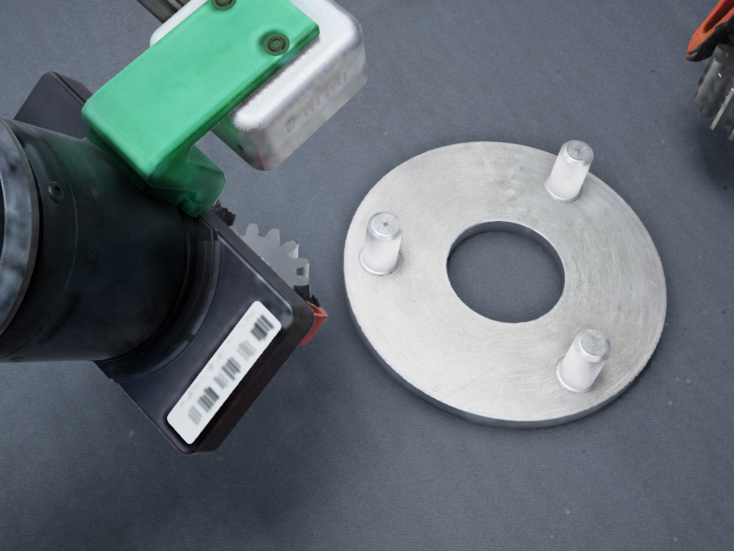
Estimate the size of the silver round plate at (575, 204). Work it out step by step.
Physical span ≈ 13.7 cm
Opposite edges: (343, 287), (665, 282)
Span in pixels = √((665 − 343)² + (287 − 282)²) = 322 px
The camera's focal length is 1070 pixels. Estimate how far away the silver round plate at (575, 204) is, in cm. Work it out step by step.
Distance = focal length × physical span / span in pixels = 1070 × 13.7 / 322 = 45.5 cm
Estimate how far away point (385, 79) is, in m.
0.509
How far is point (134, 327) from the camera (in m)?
0.265
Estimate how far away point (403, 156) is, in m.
0.486
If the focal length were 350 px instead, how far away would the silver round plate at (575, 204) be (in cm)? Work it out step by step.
Distance = focal length × physical span / span in pixels = 350 × 13.7 / 322 = 14.9 cm
